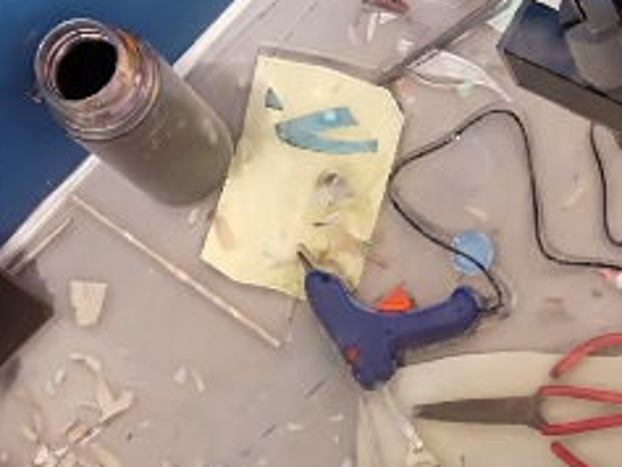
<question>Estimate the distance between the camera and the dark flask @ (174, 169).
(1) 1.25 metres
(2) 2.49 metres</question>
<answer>1</answer>
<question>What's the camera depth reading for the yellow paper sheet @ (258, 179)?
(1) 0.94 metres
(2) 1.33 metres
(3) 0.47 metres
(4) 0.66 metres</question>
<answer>2</answer>
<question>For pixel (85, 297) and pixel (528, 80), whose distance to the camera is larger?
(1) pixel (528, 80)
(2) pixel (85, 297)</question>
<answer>2</answer>
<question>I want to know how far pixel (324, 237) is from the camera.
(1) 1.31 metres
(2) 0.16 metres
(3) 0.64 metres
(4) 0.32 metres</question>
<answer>1</answer>
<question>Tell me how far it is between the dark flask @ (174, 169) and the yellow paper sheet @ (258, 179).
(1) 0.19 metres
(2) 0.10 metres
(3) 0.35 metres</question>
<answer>2</answer>
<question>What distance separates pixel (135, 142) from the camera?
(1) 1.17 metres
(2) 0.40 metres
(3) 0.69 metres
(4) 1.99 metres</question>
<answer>1</answer>
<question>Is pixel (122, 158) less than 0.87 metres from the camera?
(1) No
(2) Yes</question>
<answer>1</answer>
